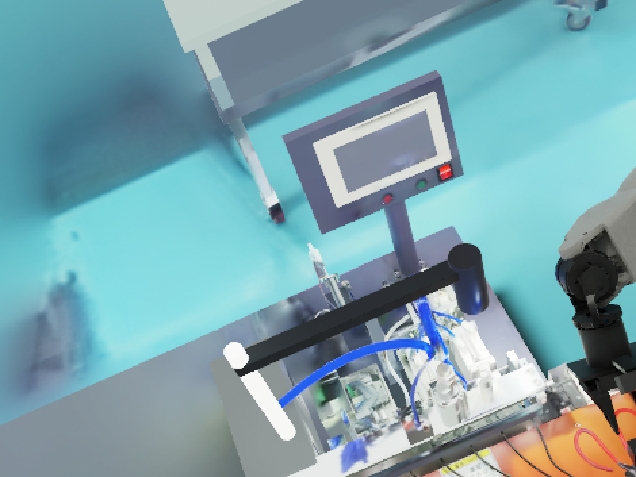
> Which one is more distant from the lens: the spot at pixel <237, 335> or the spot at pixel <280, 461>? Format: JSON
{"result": "spot at pixel <237, 335>"}
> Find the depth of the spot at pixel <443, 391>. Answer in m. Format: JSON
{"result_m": 1.13}
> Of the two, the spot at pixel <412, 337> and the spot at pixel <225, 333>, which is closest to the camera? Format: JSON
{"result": "spot at pixel <412, 337>"}
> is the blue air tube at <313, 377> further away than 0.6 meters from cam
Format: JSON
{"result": true}
